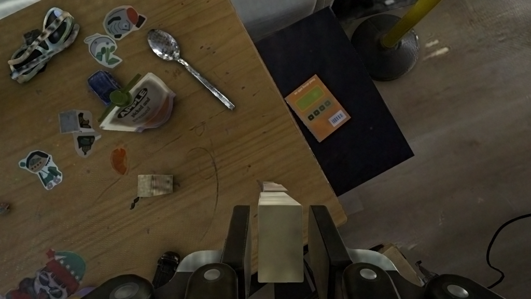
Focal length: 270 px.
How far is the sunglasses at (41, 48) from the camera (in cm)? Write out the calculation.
Actual size ~ 12.6 cm
Opposite edges: (17, 80), (70, 14)
Size in pixels = sqrt((70 - 17)**2 + (80 - 14)**2) = 85 px
Depth = focal length * actual size / size in pixels = 270 * 12.6 / 85 = 40.0 cm
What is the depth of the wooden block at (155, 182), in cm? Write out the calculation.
Actual size ~ 2.5 cm
Opposite edges: (155, 175), (155, 195)
Size in pixels = 195 - 175 = 20 px
Depth = focal length * actual size / size in pixels = 270 * 2.5 / 20 = 33.8 cm
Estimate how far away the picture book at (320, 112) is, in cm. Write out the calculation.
Actual size ~ 19.4 cm
Opposite edges: (299, 86), (335, 130)
Size in pixels = sqrt((335 - 299)**2 + (130 - 86)**2) = 57 px
Depth = focal length * actual size / size in pixels = 270 * 19.4 / 57 = 91.9 cm
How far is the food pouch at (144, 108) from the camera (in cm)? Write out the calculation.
Actual size ~ 7.8 cm
Opposite edges: (123, 130), (167, 86)
Size in pixels = sqrt((167 - 123)**2 + (130 - 86)**2) = 62 px
Depth = focal length * actual size / size in pixels = 270 * 7.8 / 62 = 34.0 cm
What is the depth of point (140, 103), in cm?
31.2
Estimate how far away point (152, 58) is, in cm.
40.6
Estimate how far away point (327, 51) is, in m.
0.96
